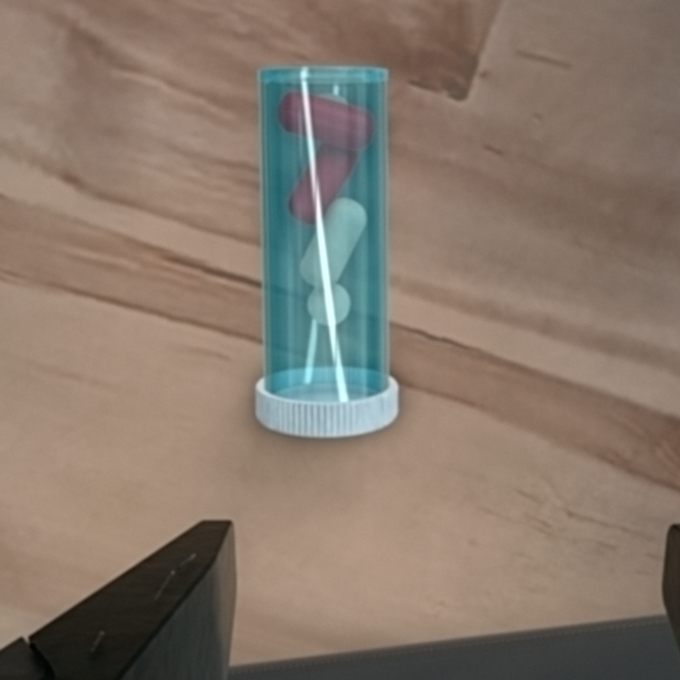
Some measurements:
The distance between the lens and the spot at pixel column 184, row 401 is 7.5 inches.
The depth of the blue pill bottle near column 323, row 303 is 6.3 inches.
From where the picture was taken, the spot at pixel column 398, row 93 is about 6.8 inches away.
